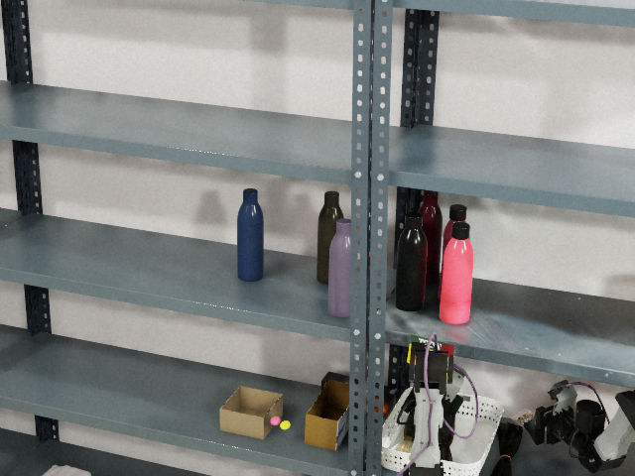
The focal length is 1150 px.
The larger object between the bottle at <251, 226> and the pink bottle at <455, 294> turns out to be the bottle.
From the viewpoint of this photo, the bottle at <251, 226> is 9 ft away.
